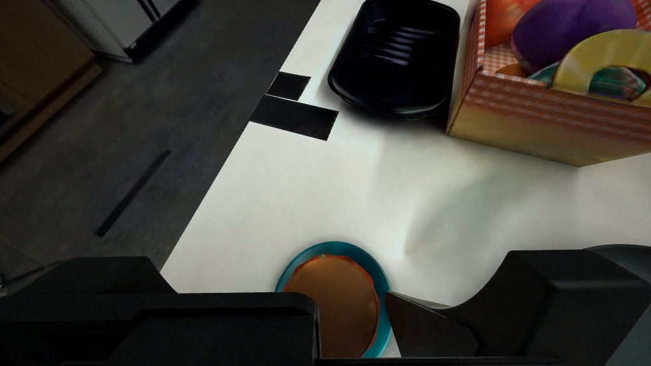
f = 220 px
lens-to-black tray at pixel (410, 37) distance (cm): 35.3
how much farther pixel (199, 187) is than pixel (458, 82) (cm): 83.7
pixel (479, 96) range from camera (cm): 19.8
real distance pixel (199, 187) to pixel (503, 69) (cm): 118.6
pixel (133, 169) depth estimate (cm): 115.0
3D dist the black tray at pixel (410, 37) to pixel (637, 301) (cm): 40.8
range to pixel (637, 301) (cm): 4.2
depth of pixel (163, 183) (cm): 110.8
